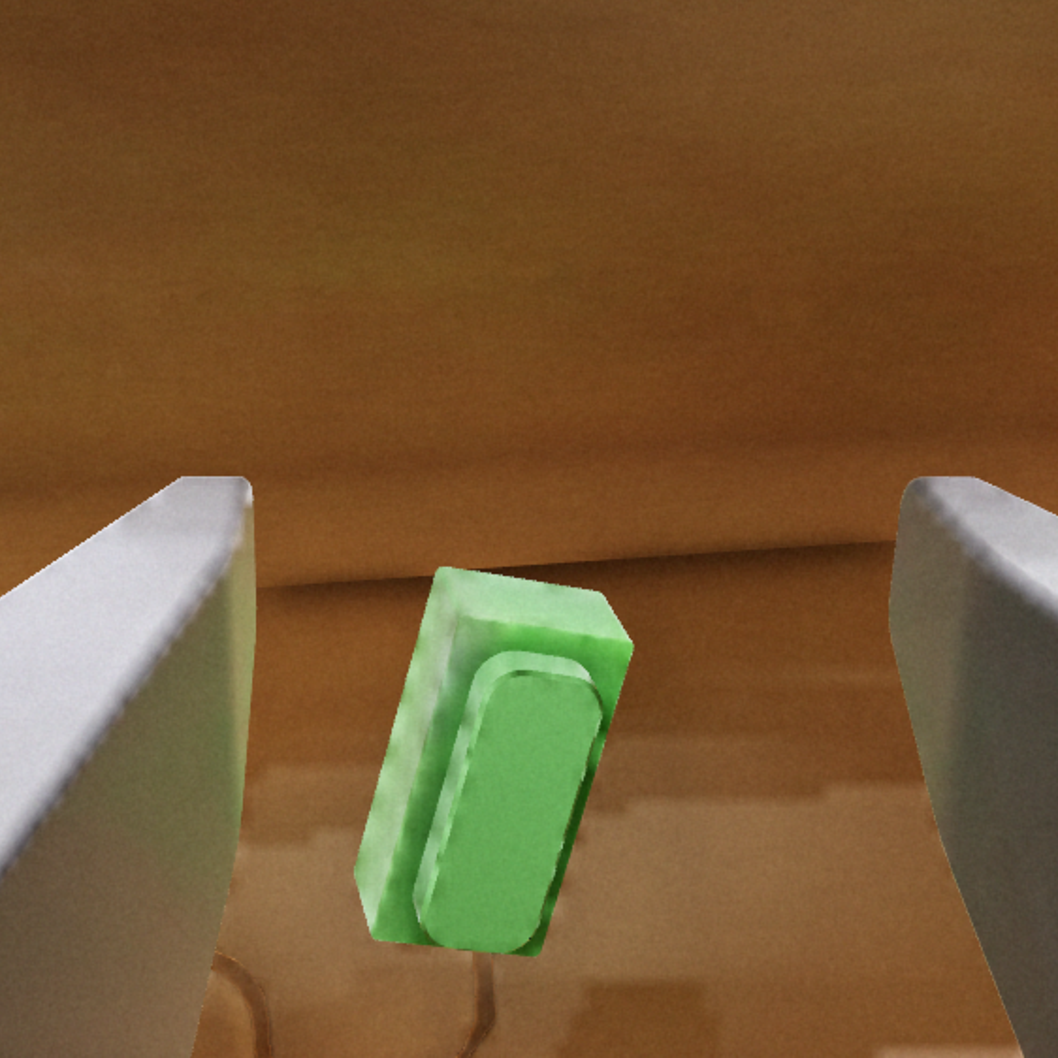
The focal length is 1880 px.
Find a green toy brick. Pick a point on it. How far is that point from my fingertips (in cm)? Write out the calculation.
Where the fingertips would meet: pixel (575, 563), depth ≈ 11.3 cm
Green toy brick: pixel (526, 663), depth ≈ 15.6 cm
Forward = object depth − fingertip depth = 15.6 − 11.3 = 4.3 cm
Right of the fingertips ≈ -0.2 cm
Down from the fingertips ≈ 1.4 cm
Straight-line distance = √(forward² + right² + down²) = √(4.3² + (-0.2)² + 1.4²) = 4.5 cm
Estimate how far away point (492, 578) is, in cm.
16.6
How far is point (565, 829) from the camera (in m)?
0.160
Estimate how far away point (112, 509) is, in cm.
24.0
